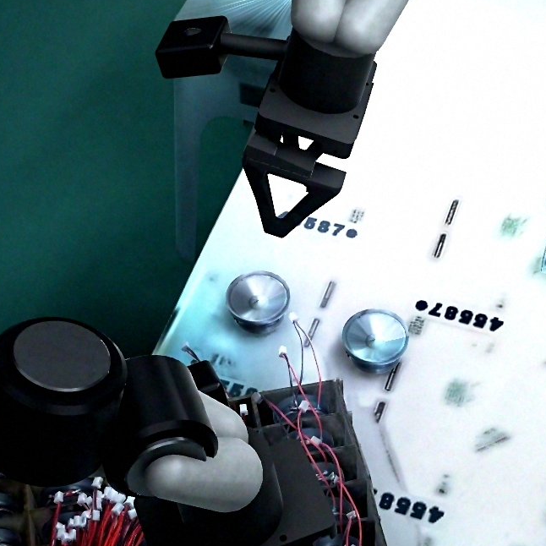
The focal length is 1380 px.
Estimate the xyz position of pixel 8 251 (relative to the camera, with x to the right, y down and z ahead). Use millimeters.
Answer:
(-422, -34, 2204)

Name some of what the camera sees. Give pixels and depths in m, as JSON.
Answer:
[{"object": "small loudspeaker", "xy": [315, 402], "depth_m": 1.055}]

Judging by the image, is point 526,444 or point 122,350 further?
point 122,350

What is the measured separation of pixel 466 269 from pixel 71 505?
0.406 metres

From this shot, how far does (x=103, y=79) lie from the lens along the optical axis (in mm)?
2447

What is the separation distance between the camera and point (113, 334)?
2.088 m

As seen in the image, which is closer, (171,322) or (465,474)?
(465,474)

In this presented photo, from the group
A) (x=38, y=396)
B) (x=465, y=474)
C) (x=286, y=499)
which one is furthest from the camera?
(x=465, y=474)

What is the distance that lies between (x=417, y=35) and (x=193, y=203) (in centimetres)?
74.0

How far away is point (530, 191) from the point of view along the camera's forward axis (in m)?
1.247

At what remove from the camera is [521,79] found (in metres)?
1.340

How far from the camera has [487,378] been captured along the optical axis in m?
1.121

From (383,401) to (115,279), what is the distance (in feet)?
3.611

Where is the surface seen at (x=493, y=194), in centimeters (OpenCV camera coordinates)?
(19.9, -7.1, 124.6)

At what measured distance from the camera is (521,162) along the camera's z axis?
1270 millimetres

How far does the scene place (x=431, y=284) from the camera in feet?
3.888

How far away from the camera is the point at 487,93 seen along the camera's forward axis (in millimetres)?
1330

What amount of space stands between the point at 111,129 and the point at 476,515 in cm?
145.7
